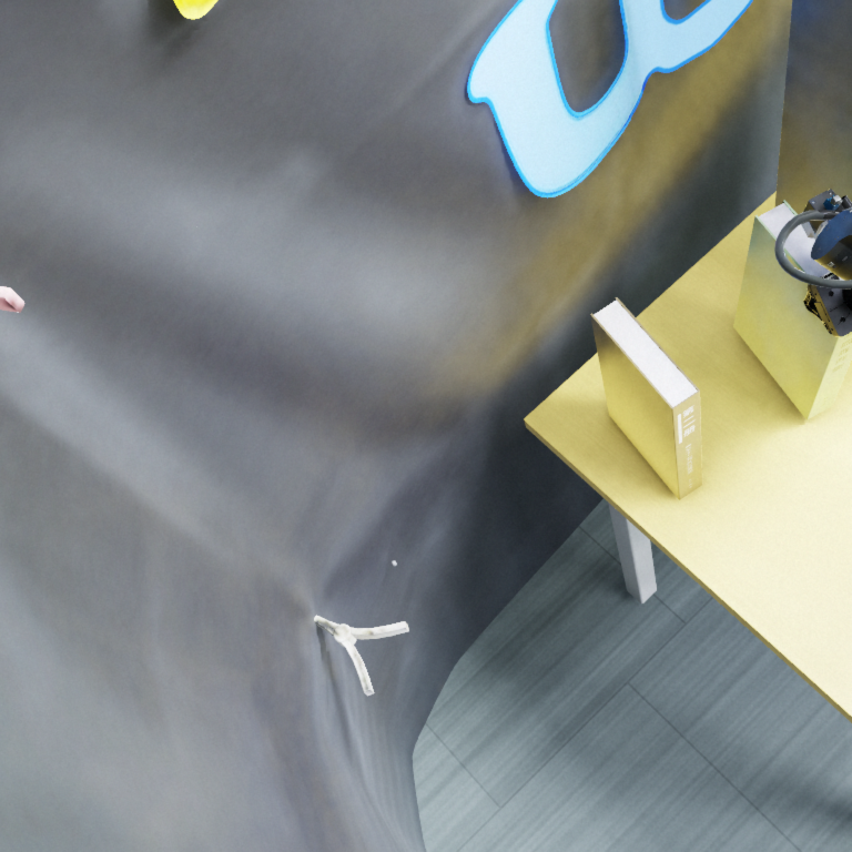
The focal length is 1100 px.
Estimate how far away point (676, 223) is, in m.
1.722
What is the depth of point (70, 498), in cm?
82.4
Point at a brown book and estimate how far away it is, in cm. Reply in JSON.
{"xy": [666, 419], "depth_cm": 128.9}
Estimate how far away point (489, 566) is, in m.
2.023
